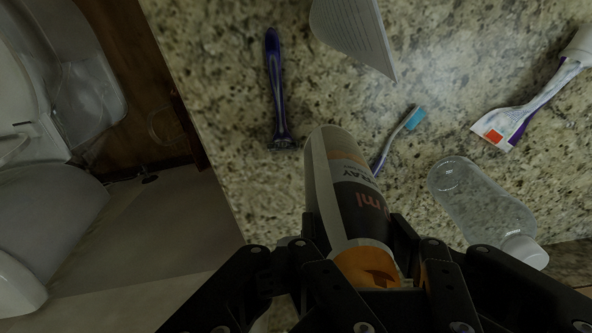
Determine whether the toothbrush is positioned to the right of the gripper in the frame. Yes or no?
yes

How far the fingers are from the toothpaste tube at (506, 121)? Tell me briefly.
Close to 0.269 m.

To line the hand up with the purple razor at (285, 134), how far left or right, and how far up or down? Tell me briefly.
Approximately 0.048 m left and 0.036 m up.

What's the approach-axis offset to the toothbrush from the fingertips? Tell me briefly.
About 0.165 m.

